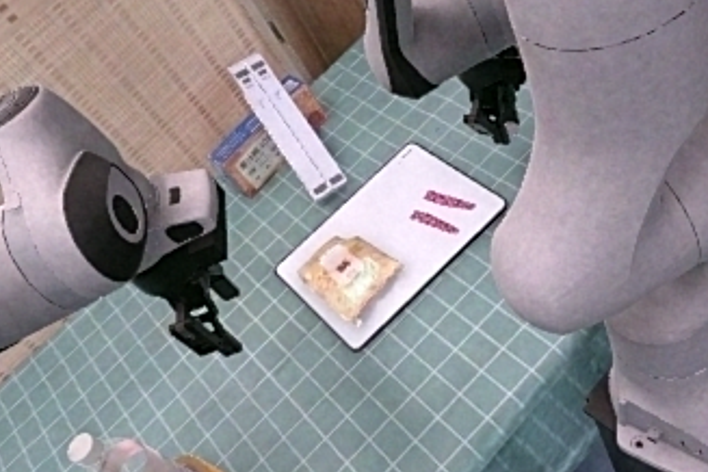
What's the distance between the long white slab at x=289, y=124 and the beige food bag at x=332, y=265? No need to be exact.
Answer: ~27 cm
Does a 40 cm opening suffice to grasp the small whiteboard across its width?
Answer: yep
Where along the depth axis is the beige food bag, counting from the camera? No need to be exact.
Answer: ~103 cm
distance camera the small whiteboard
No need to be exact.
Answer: ~102 cm
